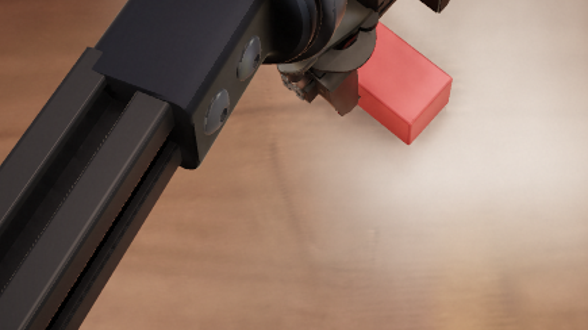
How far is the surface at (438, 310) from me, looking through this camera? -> 39.1cm
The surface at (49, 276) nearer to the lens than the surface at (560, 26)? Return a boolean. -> true
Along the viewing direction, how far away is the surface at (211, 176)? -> 41.8cm
